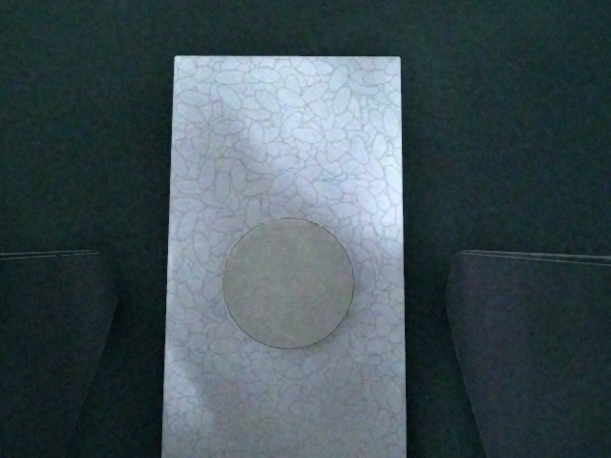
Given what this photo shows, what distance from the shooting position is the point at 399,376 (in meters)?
0.089

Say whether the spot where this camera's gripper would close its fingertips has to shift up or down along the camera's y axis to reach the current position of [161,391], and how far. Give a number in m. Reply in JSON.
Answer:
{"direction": "down", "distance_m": 0.022}

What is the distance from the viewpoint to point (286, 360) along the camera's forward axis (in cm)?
8.9

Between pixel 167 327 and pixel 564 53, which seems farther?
pixel 564 53

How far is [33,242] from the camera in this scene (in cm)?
11.6

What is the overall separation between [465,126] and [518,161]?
0.012 meters

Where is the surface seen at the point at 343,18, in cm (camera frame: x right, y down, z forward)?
(0.7, -4.1, 12.1)

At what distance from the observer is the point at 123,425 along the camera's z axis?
4.39 inches

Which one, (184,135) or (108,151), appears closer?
(184,135)

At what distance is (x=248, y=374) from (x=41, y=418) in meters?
0.028

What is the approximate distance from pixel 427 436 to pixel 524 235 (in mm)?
41

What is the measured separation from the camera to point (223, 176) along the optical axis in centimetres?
9.2

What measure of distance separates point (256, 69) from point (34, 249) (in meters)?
0.055

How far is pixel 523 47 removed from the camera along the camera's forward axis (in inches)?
4.73

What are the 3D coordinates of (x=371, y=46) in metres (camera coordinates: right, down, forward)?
(0.013, -0.035, 0.120)

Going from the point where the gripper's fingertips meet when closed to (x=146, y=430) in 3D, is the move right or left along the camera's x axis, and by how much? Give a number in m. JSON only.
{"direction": "left", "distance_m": 0.024}

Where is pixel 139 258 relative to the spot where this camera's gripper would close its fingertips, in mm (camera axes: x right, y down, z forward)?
(-26, -2, 6)

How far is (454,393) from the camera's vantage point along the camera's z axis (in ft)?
0.368

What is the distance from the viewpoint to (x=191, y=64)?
95mm

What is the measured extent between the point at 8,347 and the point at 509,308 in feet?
0.199

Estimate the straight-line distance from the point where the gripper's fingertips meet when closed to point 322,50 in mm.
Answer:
44

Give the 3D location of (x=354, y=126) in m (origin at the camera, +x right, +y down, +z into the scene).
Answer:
(0.007, -0.015, 0.093)

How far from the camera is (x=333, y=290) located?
0.089 meters

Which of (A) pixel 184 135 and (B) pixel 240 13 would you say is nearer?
(A) pixel 184 135
